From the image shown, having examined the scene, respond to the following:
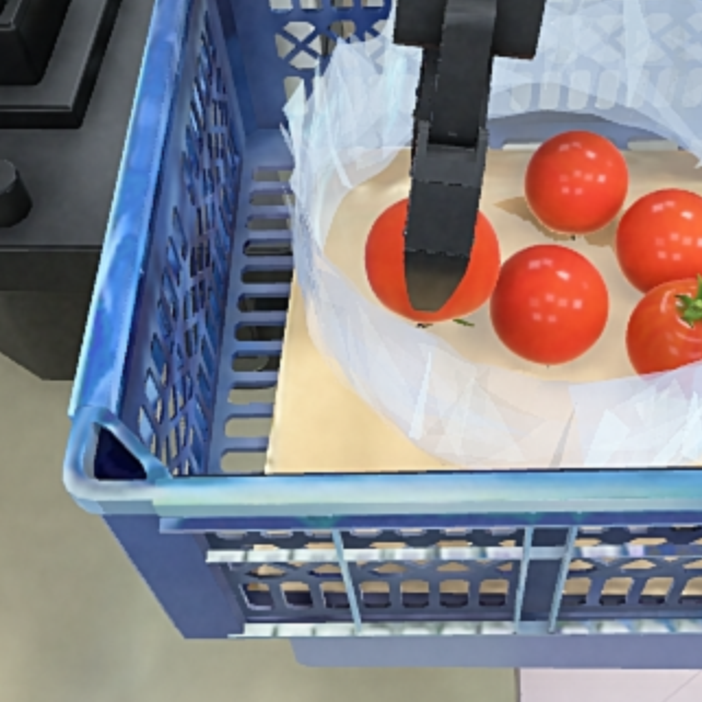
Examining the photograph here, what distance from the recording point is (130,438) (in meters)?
0.364

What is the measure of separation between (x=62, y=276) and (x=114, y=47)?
304 millimetres

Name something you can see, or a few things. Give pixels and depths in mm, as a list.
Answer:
- blue crate (108,403): 375 mm
- red tomato (670,248): 514 mm

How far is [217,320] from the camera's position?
565 mm

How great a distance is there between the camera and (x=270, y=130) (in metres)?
0.655

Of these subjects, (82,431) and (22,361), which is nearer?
(82,431)

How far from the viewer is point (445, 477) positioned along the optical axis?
1.141 feet

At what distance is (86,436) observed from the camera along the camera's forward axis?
365 millimetres

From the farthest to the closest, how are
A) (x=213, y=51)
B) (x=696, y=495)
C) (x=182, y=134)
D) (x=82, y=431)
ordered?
(x=213, y=51), (x=182, y=134), (x=82, y=431), (x=696, y=495)

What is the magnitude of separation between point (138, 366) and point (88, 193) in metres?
0.697

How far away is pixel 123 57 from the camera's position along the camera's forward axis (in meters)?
1.167

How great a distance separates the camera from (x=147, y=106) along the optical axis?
45.5 centimetres

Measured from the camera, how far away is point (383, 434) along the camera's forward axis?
0.526 m

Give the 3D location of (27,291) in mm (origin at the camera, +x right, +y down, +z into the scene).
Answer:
(-335, -62, 1079)

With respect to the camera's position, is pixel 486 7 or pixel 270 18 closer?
pixel 486 7

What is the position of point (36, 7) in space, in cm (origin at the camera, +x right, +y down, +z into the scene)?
(-33.5, -36.5, 108.5)

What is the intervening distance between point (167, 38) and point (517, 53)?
0.185 metres

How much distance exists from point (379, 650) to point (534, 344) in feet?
0.586
